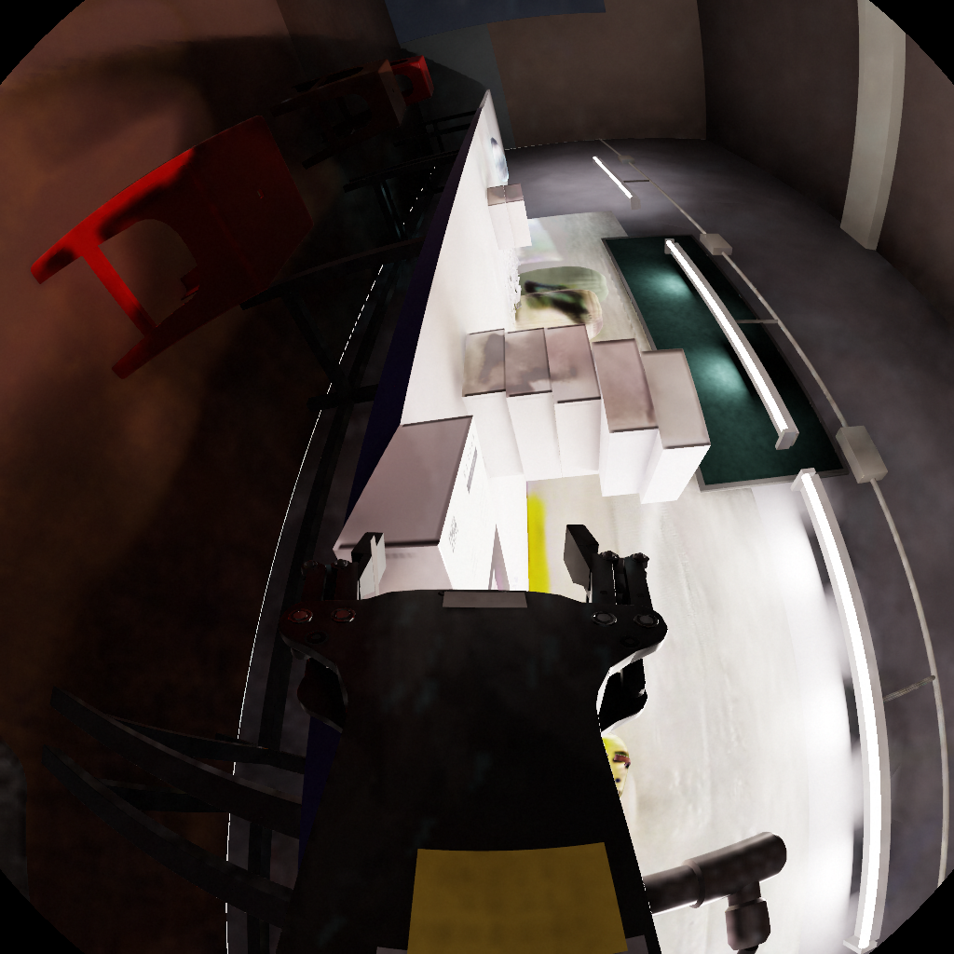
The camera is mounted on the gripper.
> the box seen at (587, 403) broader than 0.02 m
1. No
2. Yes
2
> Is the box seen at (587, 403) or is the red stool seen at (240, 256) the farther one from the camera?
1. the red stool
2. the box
1
